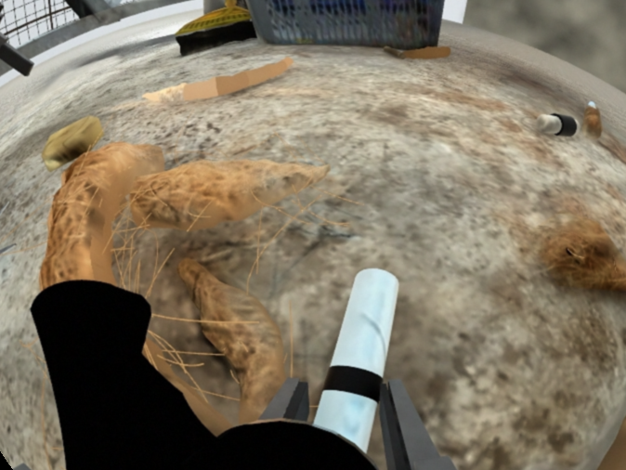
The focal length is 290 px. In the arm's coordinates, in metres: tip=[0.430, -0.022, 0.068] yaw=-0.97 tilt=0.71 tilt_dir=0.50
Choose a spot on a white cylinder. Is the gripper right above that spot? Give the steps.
White cylinder: pixel (365, 322)
Where the gripper would land: (341, 404)
Error right in the image ≈ 0.007 m
Error up in the image ≈ 0.026 m
Image right, in the arm's axes = (cos(yaw), sin(yaw)) = (cos(-0.97), sin(-0.97)) = (0.565, -0.825)
Image up, in the arm's axes = (-sin(yaw), cos(yaw)) = (0.825, 0.565)
Move = error right × image right + error up × image up = 0.007 × (0.565, -0.825) + 0.026 × (0.825, 0.565) = (0.025, 0.009) m
New position = tip + move = (0.430, -0.022) + (0.025, 0.009) = (0.455, -0.013) m
Length of the move = √(0.025² + 0.009²) = 0.027 m
Lined up (within 0.02 m)? 0.027 ≥ 0.02, so no
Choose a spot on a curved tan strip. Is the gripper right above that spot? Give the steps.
Curved tan strip: pixel (186, 91)
Where the gripper would land: (341, 404)
Error right in the image ≈ -0.190 m
Error up in the image ≈ 0.276 m
Image right, in the arm's axes = (cos(yaw), sin(yaw)) = (cos(-0.97), sin(-0.97)) = (0.565, -0.825)
Image up, in the arm's axes = (-sin(yaw), cos(yaw)) = (0.825, 0.565)
Move = error right × image right + error up × image up = -0.190 × (0.565, -0.825) + 0.276 × (0.825, 0.565) = (0.120, 0.313) m
New position = tip + move = (0.430, -0.022) + (0.120, 0.313) = (0.550, 0.291) m
Length of the move = √(0.120² + 0.313²) = 0.335 m
Lined up (within 0.02 m)? 0.335 ≥ 0.02, so no
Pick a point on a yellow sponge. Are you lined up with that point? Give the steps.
Yellow sponge: pixel (71, 148)
Where the gripper would land: (341, 404)
Error right in the image ≈ -0.273 m
Error up in the image ≈ 0.157 m
Image right, in the arm's axes = (cos(yaw), sin(yaw)) = (cos(-0.97), sin(-0.97)) = (0.565, -0.825)
Image up, in the arm's axes = (-sin(yaw), cos(yaw)) = (0.825, 0.565)
Move = error right × image right + error up × image up = -0.273 × (0.565, -0.825) + 0.157 × (0.825, 0.565) = (-0.025, 0.314) m
New position = tip + move = (0.430, -0.022) + (-0.025, 0.314) = (0.405, 0.292) m
Length of the move = √((-0.025)² + 0.314²) = 0.315 m
Lined up (within 0.02 m)? 0.315 ≥ 0.02, so no
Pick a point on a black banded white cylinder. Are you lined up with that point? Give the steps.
Black banded white cylinder: pixel (566, 124)
Where the gripper would land: (341, 404)
Error right in the image ≈ 0.283 m
Error up in the image ≈ 0.287 m
Image right, in the arm's axes = (cos(yaw), sin(yaw)) = (cos(-0.97), sin(-0.97)) = (0.565, -0.825)
Image up, in the arm's axes = (-sin(yaw), cos(yaw)) = (0.825, 0.565)
Move = error right × image right + error up × image up = 0.283 × (0.565, -0.825) + 0.287 × (0.825, 0.565) = (0.397, -0.071) m
New position = tip + move = (0.430, -0.022) + (0.397, -0.071) = (0.827, -0.093) m
Length of the move = √(0.397² + (-0.071)²) = 0.403 m
Lined up (within 0.02 m)? 0.403 ≥ 0.02, so no
